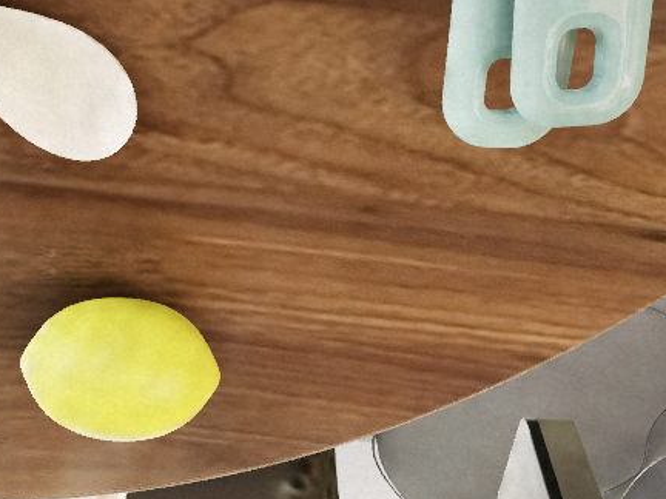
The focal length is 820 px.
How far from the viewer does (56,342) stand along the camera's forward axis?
0.805 ft

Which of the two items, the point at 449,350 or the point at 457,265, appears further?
the point at 449,350

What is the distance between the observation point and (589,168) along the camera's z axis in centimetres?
24.8

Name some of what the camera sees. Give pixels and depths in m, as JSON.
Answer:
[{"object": "blue measuring scoop", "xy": [532, 83], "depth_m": 0.140}, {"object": "yellow lemon", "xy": [171, 367], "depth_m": 0.248}, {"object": "wooden spoon", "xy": [94, 100], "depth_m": 0.221}]

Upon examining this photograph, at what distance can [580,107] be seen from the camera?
0.141 metres

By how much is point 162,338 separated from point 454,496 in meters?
1.262

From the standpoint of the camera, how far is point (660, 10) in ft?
0.713

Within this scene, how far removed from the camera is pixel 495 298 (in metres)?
0.280

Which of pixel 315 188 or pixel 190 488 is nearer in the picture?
pixel 315 188

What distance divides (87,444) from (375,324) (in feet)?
0.429

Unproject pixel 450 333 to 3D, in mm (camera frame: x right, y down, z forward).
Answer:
(41, 30, 290)

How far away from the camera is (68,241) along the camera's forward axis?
10.11 inches

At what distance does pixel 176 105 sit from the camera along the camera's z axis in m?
0.228

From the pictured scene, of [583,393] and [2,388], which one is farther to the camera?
[583,393]

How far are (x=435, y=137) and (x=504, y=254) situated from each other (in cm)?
5.2

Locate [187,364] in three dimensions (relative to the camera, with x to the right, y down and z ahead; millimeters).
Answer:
(-45, 36, 252)

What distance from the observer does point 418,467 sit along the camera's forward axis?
137.7cm
